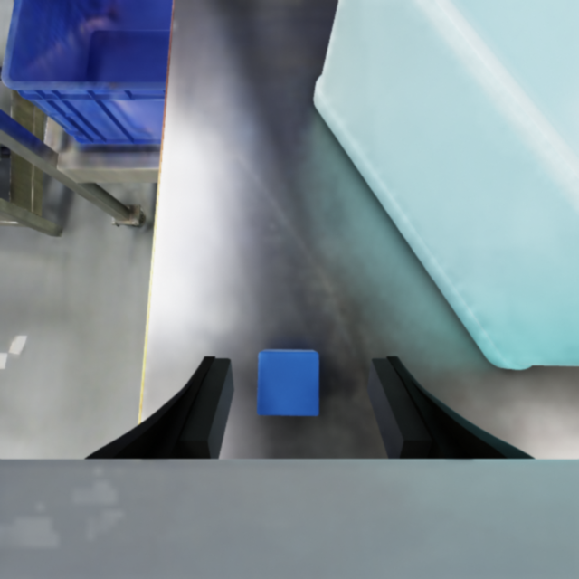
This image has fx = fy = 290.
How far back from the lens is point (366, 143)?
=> Its depth is about 19.3 cm.
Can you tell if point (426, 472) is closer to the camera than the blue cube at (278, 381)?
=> yes
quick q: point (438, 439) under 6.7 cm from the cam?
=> no
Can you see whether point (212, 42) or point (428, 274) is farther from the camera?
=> point (212, 42)
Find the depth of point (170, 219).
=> Estimated at 21.3 cm.
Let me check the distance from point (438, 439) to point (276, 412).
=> Around 8.3 cm.
